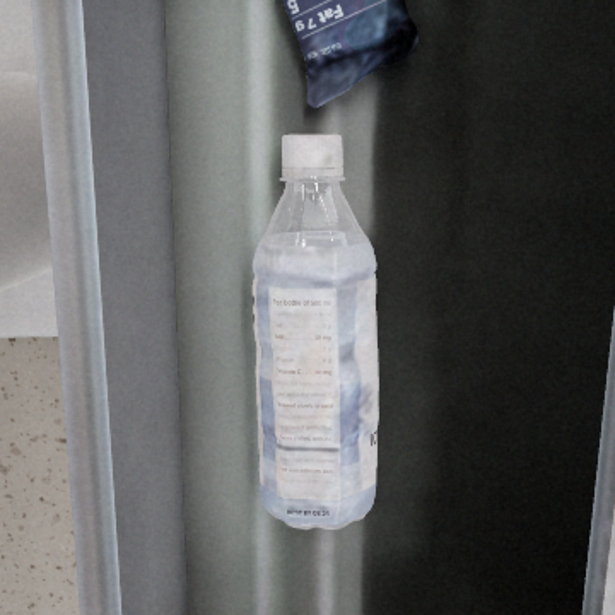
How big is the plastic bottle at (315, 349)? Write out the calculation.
Actual size ≈ 17.6 cm
Edge pixels: (311, 177), (321, 527)
Apparent size = √((321 - 311)² + (527 - 177)²) = 350 px
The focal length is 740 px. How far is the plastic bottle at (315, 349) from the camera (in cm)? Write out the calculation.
Distance = focal length × actual size / apparent size = 740 × 17.6 / 350 = 37.2 cm
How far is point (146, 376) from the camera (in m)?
0.358
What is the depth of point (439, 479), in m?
0.445
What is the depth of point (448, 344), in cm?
42.5
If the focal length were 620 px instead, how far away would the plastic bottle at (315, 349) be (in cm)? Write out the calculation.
Distance = focal length × actual size / apparent size = 620 × 17.6 / 350 = 31.2 cm
